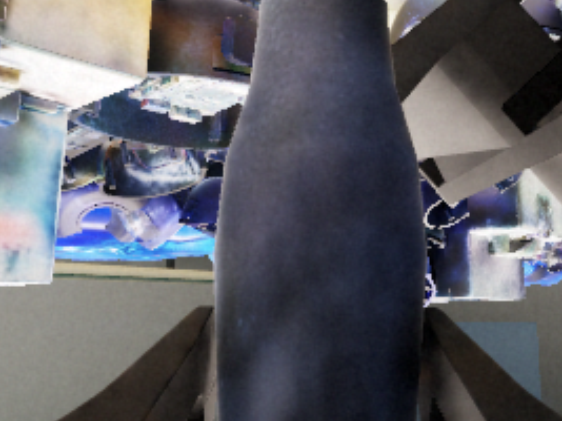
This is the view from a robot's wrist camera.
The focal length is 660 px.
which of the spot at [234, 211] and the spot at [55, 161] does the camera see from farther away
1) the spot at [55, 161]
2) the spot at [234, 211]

1

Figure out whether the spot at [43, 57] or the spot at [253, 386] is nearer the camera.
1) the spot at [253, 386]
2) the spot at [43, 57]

1

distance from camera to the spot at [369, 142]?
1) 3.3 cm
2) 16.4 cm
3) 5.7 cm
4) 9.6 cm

4

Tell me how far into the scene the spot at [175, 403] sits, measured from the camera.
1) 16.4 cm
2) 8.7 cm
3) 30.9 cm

2

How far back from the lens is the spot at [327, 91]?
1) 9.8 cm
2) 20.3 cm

1

